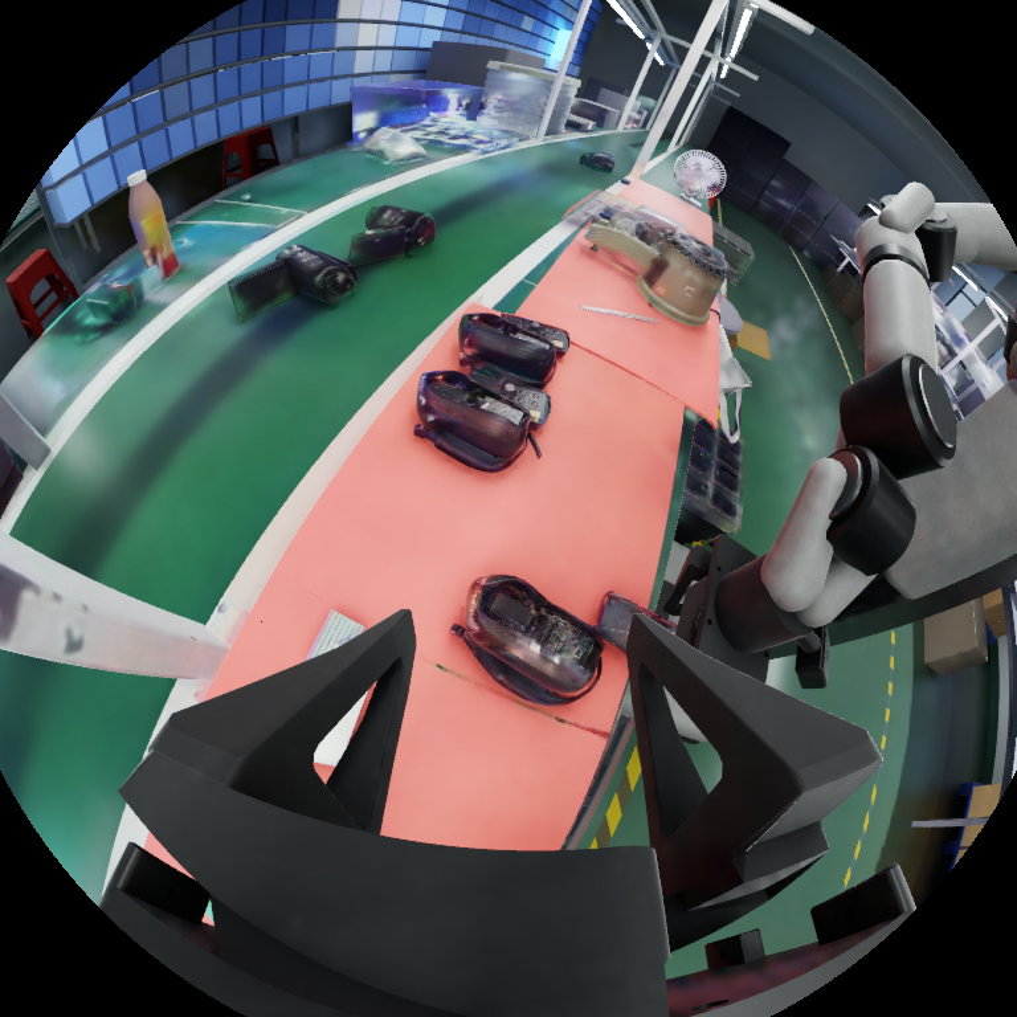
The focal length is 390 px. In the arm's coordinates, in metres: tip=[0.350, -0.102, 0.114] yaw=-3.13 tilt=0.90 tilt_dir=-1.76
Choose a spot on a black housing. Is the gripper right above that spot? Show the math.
Black housing: pixel (523, 624)
Going straight down, the gripper lands at: (458, 662)
Gap right in the image ≈ 0.041 m
Gap up in the image ≈ 0.028 m
Image right, in the arm's axes = (cos(yaw), sin(yaw)) = (cos(-3.13), sin(-3.13)) = (-1.000, -0.012)
Image up, in the arm's axes = (-sin(yaw), cos(yaw)) = (0.012, -1.000)
Move = gap right × image right + gap up × image up = 0.041 × (-1.000, -0.012) + 0.028 × (0.012, -1.000) = (-0.041, -0.028) m
Goal = tip + move = (0.350, -0.102) + (-0.041, -0.028) = (0.309, -0.130) m
Distance to move = √((-0.041)² + (-0.028)²) = 0.050 m
Lined up (within 0.02 m)? 0.050 ≥ 0.02, so no
